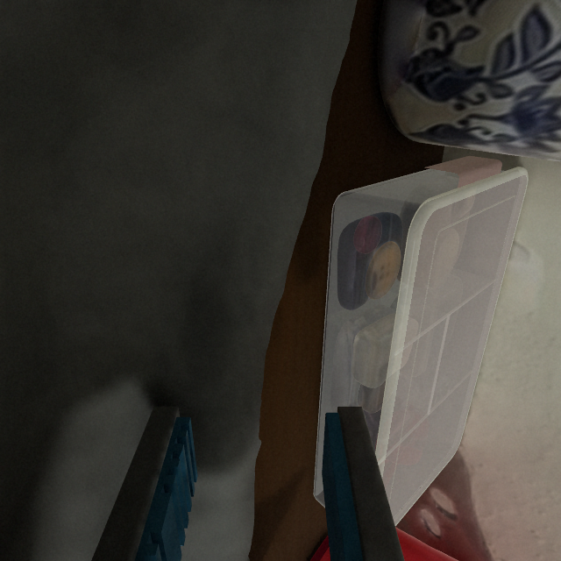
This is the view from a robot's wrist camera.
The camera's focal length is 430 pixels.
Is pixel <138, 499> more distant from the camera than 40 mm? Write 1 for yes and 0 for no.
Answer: 1
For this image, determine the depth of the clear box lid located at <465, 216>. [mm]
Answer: 151 mm
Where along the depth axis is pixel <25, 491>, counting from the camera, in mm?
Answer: 88 mm
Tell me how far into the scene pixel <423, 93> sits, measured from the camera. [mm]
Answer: 139 mm
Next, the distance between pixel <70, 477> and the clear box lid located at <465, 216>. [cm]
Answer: 14.3 cm
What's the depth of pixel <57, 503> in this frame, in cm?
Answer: 10.5 cm
